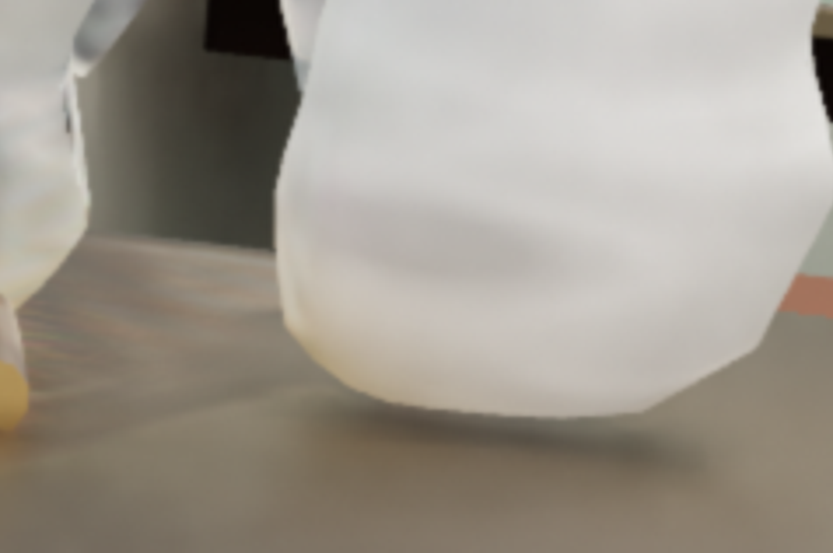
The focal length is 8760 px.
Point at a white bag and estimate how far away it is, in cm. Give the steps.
Location: (561, 124)
Endpoints: (301, 105), (821, 105)
Size in pixels = 821 - 301 = 520 px
Physical size ≈ 14.7 cm
Distance from the camera = focal length · physical size / size in pixels = 8760 · 14.7 / 520 = 247.6 cm
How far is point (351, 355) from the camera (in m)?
2.472
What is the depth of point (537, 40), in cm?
240.9
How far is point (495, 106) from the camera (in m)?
2.414
